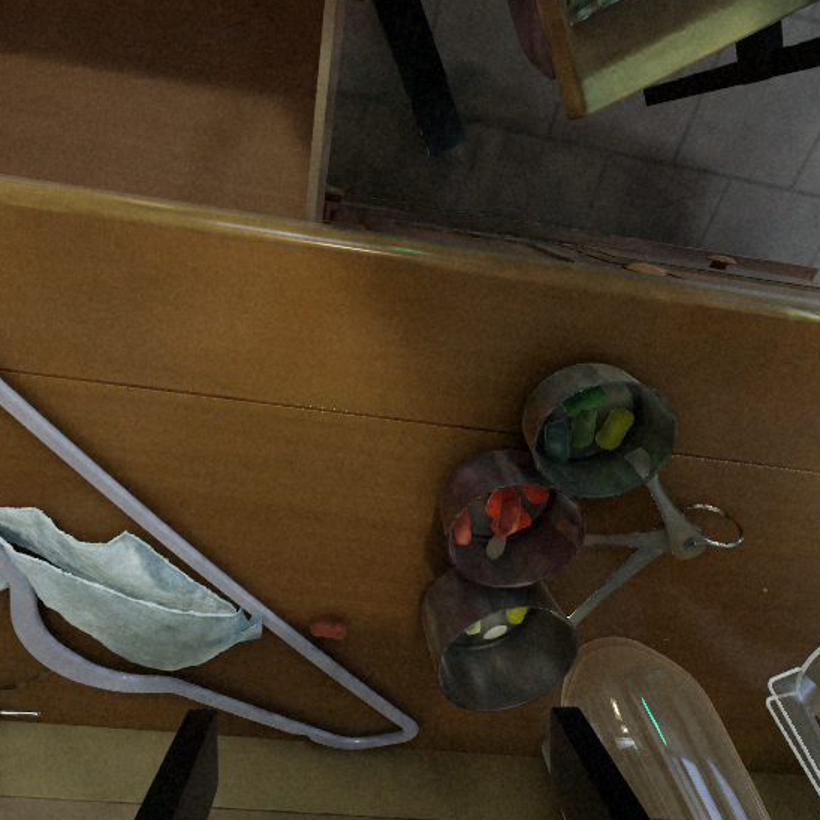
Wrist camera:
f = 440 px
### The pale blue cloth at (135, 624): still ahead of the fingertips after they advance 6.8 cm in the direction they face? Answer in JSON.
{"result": true}

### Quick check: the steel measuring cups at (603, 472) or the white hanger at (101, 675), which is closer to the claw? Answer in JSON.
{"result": "steel measuring cups"}

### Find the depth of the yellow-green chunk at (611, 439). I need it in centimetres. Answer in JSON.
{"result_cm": 22.5}

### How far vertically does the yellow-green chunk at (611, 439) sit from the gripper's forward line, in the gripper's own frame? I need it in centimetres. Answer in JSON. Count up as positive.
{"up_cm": 5.8}

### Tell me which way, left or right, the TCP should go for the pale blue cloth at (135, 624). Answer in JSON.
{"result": "left"}

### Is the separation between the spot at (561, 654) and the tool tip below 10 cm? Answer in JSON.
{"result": false}

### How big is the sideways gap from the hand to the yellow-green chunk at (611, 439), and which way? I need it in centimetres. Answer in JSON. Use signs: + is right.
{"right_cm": 12.2}

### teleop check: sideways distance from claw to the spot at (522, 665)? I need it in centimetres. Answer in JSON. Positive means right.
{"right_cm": 9.7}

